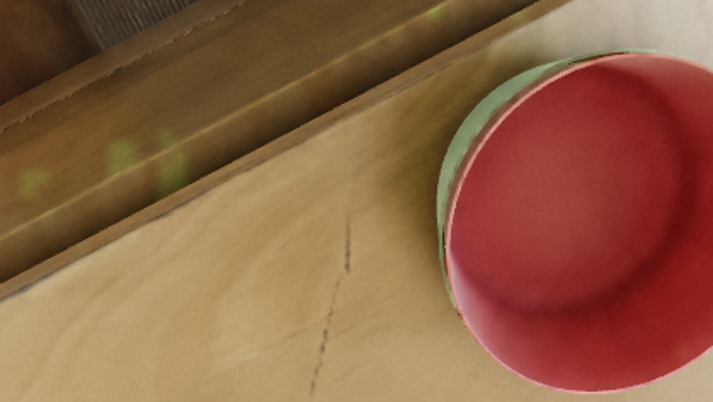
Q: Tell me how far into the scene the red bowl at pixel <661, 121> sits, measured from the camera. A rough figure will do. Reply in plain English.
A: Depth: 36 centimetres.
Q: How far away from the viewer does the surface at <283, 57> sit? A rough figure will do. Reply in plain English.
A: Its depth is about 44 centimetres.
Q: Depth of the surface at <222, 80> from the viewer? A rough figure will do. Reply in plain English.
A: The camera is 46 centimetres from the surface at <222, 80>.
